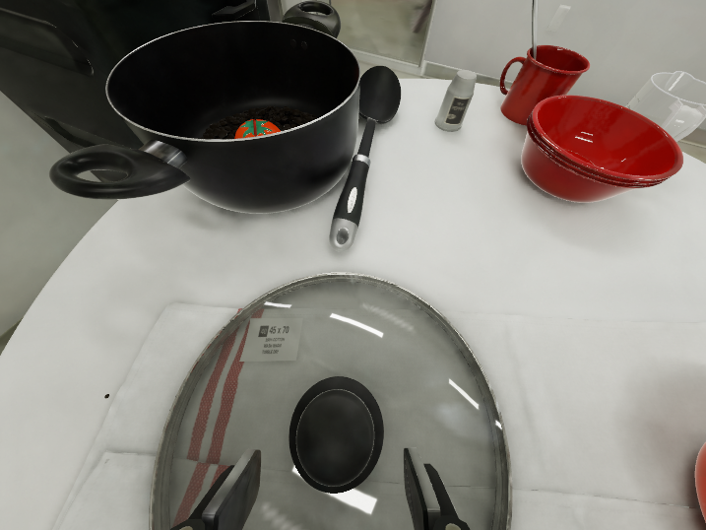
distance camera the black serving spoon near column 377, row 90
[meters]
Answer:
The depth is 0.38 meters.
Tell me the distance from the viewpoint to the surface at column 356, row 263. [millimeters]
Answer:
The surface at column 356, row 263 sits about 254 millimeters away.
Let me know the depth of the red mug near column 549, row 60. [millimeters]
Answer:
357 millimeters.
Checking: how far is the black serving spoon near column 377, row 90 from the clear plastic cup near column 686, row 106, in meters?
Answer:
~0.40 meters
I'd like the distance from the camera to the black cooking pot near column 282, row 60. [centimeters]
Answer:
32 centimeters from the camera.
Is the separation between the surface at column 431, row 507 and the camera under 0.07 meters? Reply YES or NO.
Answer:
NO
